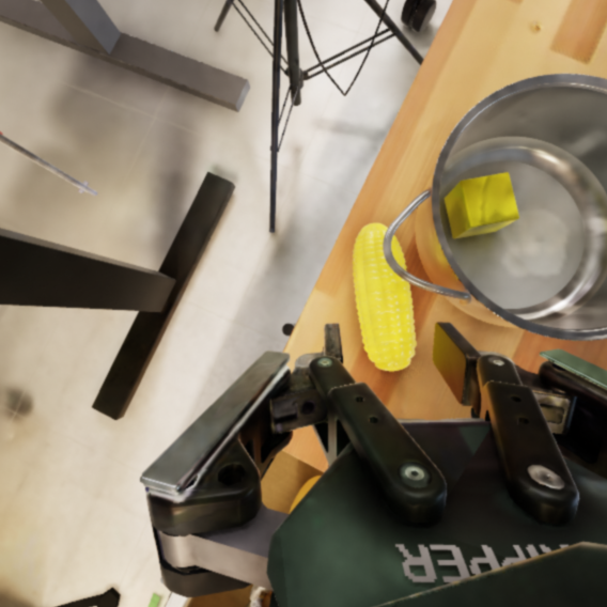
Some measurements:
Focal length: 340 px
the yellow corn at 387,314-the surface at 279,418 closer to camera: The surface at 279,418
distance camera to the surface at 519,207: 22 centimeters
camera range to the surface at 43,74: 89 centimeters
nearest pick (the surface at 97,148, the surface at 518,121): The surface at 518,121
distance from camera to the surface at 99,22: 79 centimeters
